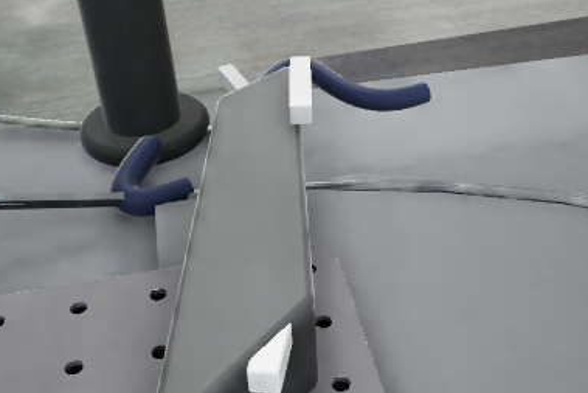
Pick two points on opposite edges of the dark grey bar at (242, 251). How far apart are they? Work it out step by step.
True size ≈ 3.8 cm
Opposite edges: (187, 240), (311, 266)
Size in the image = √((311 − 187)² + (266 − 240)²) = 127 px
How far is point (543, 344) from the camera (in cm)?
24.2
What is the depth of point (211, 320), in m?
0.20
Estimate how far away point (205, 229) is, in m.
0.23
